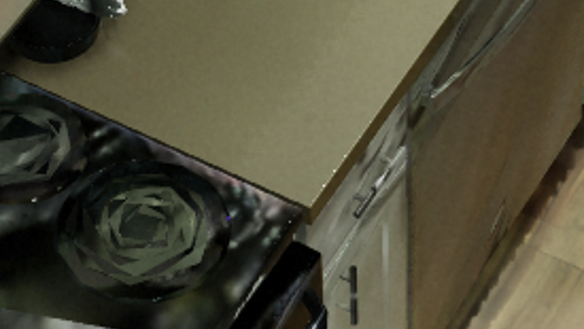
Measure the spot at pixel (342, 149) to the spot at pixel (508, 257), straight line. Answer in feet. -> 3.5 feet
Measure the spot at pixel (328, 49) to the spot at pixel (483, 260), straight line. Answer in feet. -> 2.7 feet
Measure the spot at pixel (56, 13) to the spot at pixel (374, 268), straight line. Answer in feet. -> 2.0 feet
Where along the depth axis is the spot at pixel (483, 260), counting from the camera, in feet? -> 16.2 feet
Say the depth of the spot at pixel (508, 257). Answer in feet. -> 16.8 feet
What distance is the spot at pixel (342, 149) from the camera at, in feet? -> 13.5 feet
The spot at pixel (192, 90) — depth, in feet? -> 13.7 feet
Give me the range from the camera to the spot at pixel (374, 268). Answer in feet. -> 14.7 feet
